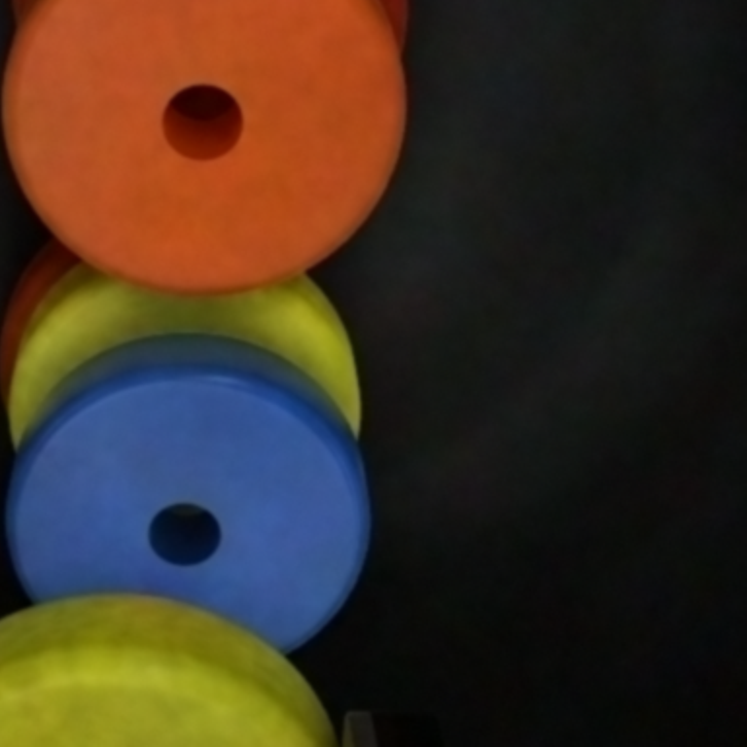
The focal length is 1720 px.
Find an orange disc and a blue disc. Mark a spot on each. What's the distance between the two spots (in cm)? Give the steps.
Orange disc: pixel (94, 127), depth: about 15.8 cm
Blue disc: pixel (284, 514), depth: about 17.5 cm
Offset across the image: about 4.1 cm
Depth offset = 17.5 - 15.8 = 1.7 cm
Distance = sqrt(offset across the image^2 + depth offset^2) = sqrt(4.1^2 + 1.7^2) = 4.4 cm
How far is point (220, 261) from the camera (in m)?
0.17
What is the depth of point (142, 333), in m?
0.18
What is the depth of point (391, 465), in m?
0.21
